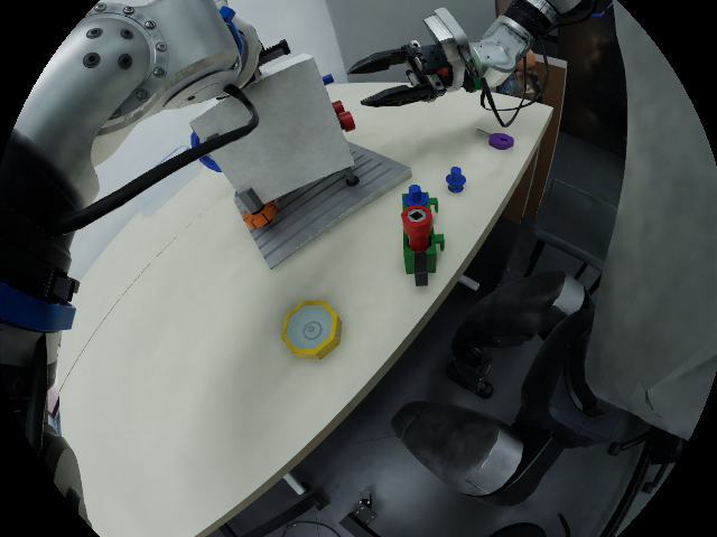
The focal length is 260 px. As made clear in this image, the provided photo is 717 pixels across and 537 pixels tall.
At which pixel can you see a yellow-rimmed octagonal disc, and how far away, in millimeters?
(309, 326), 194 millimeters

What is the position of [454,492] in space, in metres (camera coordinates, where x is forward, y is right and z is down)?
(0.572, 0.314, 0.736)

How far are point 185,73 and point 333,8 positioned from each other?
41.53 inches

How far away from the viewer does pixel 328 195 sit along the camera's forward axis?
0.984 ft

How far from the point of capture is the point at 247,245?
0.297 metres

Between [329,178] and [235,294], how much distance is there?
0.613ft

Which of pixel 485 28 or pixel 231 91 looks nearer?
pixel 231 91

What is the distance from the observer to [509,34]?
18.8 centimetres

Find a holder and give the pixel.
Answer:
[422,261]

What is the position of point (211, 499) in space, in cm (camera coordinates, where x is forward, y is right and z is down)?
(12.5, -12.2, 19.2)

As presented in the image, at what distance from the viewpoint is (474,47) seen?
0.641 ft

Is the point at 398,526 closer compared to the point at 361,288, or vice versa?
the point at 361,288

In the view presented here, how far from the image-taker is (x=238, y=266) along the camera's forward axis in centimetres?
27.8

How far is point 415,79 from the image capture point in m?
0.245

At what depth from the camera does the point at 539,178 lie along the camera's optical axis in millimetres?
964

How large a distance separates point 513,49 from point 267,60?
29.5 cm

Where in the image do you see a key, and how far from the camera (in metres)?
[503,142], 0.298 metres

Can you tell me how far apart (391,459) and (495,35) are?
1070 mm

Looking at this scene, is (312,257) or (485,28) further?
(485,28)

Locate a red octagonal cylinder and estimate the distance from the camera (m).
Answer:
(413, 224), 0.175 m

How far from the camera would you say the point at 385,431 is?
765mm
